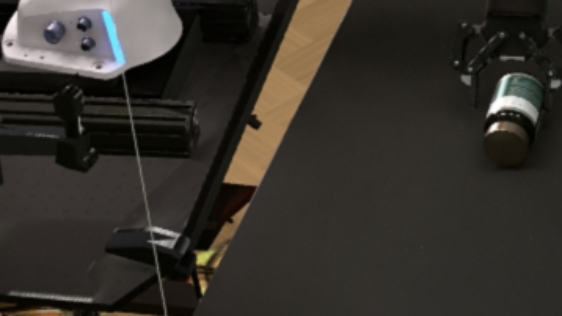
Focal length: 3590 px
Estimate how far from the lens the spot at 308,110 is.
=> Around 445 centimeters.
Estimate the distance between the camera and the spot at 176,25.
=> Around 445 centimeters.
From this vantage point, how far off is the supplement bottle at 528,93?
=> Estimated at 432 centimeters.
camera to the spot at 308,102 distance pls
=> Maybe 446 centimeters.
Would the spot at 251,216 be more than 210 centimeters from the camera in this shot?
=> Yes.
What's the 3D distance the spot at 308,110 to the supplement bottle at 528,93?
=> I get 29 centimeters.
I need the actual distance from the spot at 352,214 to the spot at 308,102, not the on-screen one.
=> About 24 centimeters.
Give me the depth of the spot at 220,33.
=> 455 centimeters, roughly.
